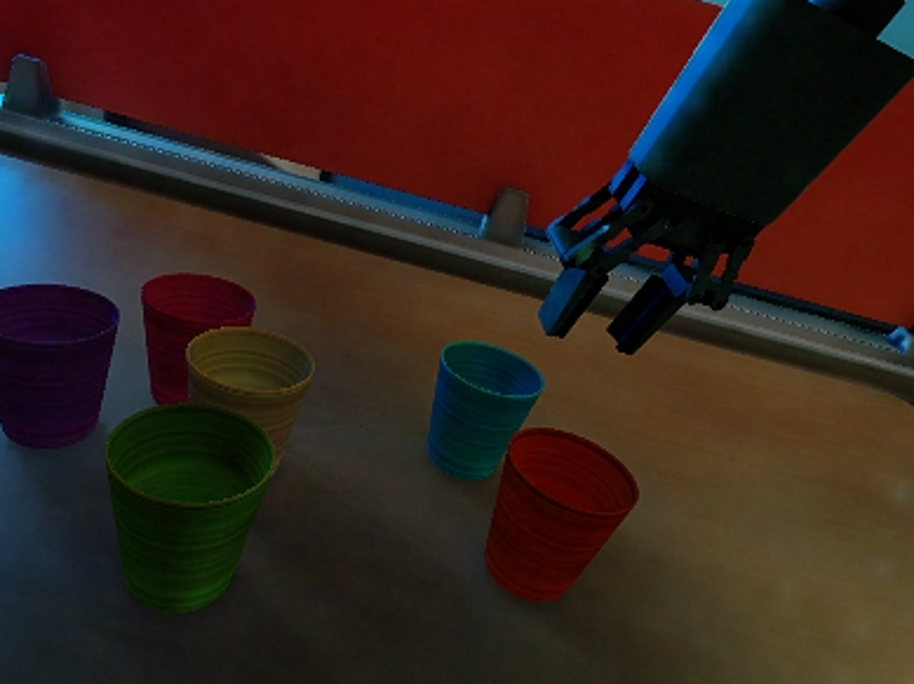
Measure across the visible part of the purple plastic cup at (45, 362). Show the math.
Physical span ≈ 10.4 cm
Edges: (45, 285), (45, 448)
Apparent span = 448 − 285 = 163 px
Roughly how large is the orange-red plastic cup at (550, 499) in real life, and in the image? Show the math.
Physical span ≈ 10.3 cm
Edges: (491, 575), (594, 444)
Apparent span = √((594 − 491)² + (575 − 444)²) = 167 px
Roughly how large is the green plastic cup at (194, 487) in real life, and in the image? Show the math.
Physical span ≈ 10.2 cm
Edges: (181, 402), (212, 601)
Apparent span = √((212 − 181)² + (601 − 402)²) = 201 px
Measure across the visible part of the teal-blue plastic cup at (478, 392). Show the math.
Physical span ≈ 10.4 cm
Edges: (435, 464), (504, 349)
Apparent span = √((504 − 435)² + (464 − 349)²) = 134 px
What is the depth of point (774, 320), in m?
0.885
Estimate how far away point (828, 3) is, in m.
0.276
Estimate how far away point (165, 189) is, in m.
0.887
